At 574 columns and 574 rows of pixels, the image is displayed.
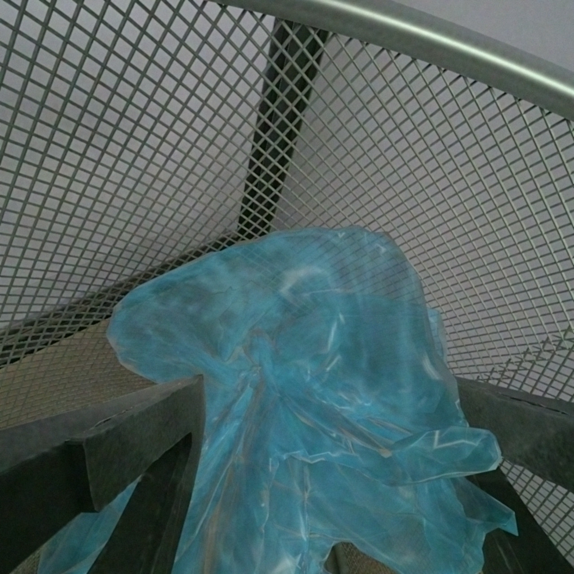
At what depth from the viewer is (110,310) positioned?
30.3 centimetres

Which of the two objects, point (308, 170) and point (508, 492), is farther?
point (308, 170)

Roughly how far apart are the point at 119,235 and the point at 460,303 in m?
0.100

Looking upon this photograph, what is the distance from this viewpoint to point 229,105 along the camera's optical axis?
6.9 centimetres

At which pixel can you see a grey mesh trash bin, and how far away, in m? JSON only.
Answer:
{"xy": [509, 64], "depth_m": 0.061}

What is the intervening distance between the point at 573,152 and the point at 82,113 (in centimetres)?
22.1

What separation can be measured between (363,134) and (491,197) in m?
0.202

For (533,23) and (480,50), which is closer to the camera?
(480,50)

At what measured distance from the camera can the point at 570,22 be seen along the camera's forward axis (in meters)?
0.155

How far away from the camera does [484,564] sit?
6.3 centimetres

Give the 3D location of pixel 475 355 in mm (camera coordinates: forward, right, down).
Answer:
(271, 153, 56)

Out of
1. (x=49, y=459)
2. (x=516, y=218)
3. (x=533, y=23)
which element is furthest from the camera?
(x=516, y=218)

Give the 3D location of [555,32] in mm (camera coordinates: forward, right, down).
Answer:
(160, 129, -122)

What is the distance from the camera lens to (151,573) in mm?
56

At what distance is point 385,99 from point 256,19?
0.683 feet

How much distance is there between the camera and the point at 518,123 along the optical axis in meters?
0.185

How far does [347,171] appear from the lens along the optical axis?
0.937ft

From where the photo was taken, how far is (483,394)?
62 millimetres
